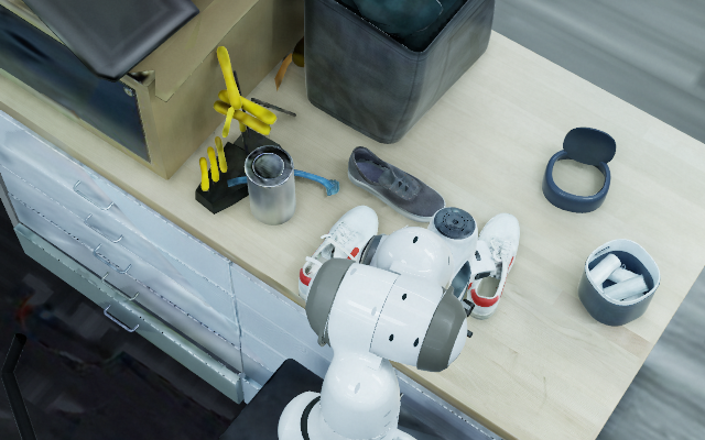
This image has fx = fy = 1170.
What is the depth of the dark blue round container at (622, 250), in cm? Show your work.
Real span ≈ 17.1 cm
Opposite edges: (598, 321), (637, 243)
Span in pixels = √((637 − 598)² + (321 − 243)²) = 87 px
Distance from the camera = focal length × real span / span in pixels = 1170 × 17.1 / 87 = 230.0 cm
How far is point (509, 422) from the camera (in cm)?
219.5
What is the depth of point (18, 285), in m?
3.297
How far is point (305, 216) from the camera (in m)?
2.423
